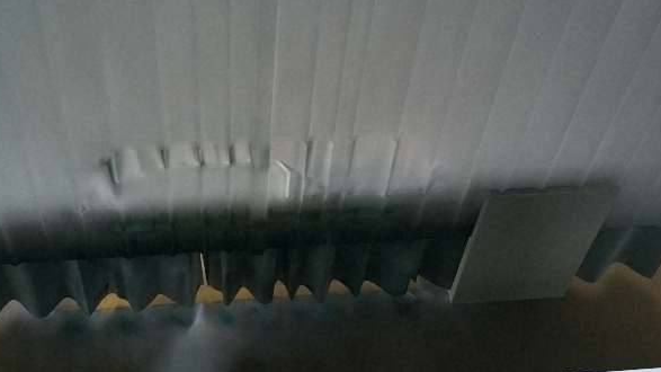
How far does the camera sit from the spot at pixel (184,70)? About 2.69 m.
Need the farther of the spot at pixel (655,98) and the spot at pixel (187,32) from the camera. I'd go with the spot at pixel (655,98).
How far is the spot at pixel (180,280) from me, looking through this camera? Its depth is about 3.60 m.
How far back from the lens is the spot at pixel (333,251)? The spot at pixel (333,251) sits about 3.59 m away.
